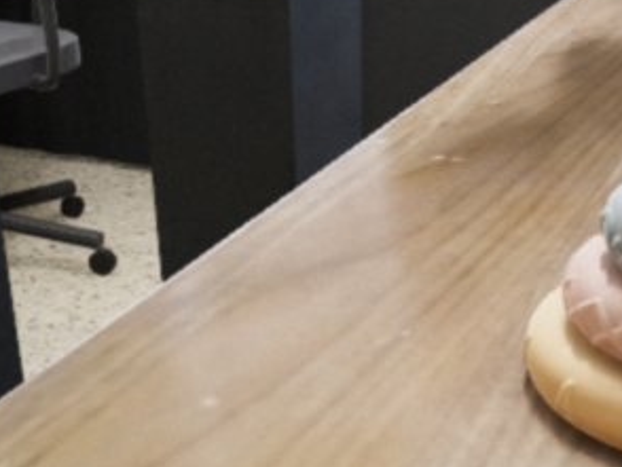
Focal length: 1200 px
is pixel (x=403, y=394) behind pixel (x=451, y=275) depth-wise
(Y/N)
N

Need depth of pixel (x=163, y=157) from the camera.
104.0 cm

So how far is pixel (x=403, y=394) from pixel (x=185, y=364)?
6.2 cm

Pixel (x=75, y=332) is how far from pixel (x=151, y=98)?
135.0 cm

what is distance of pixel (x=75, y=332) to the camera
230.0 cm

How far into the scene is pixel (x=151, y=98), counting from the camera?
102.4 cm

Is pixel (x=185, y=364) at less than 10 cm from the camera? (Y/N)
N

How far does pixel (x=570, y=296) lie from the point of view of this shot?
29.9 cm

